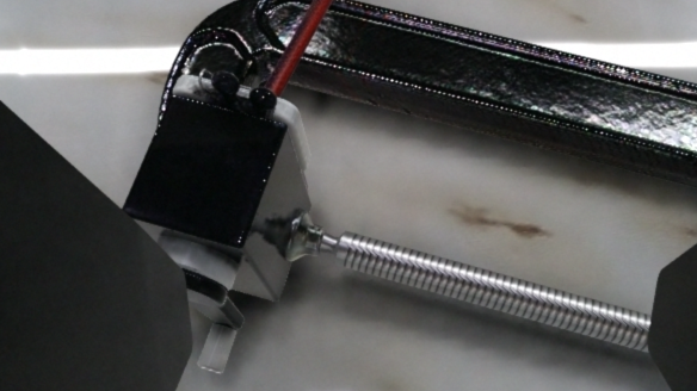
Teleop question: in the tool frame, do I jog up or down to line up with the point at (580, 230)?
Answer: Go down.
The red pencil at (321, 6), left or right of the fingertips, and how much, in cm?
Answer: Best guess: 3 centimetres left.
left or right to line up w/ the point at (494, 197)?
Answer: Easy: right.
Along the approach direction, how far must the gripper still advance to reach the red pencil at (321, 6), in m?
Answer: 0.25 metres along the approach axis.
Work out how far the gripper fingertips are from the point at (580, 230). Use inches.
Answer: That's about 10 inches.
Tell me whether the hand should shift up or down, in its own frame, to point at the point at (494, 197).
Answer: Go down.
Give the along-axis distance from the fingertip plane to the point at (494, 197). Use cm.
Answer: Roughly 23 centimetres ahead of the tips.
